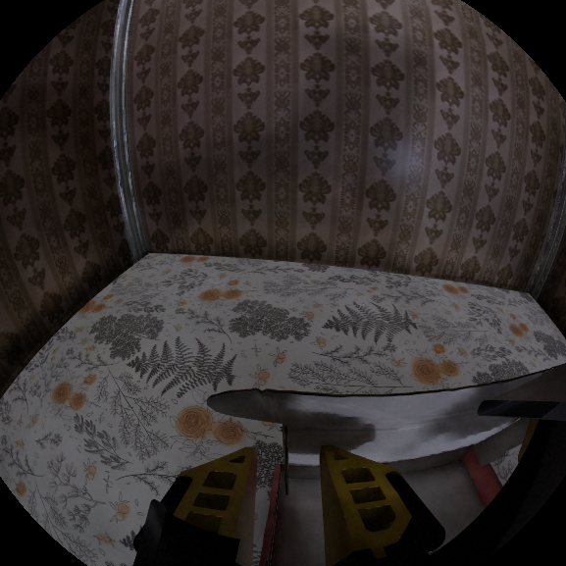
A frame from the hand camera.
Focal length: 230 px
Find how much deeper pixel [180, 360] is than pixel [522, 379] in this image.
9.1 inches

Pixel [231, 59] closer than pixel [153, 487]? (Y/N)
N

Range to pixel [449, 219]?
16.8 inches

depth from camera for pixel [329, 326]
13.3 inches

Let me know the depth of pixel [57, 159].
11.1 inches

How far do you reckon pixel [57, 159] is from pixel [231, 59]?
16.9 inches

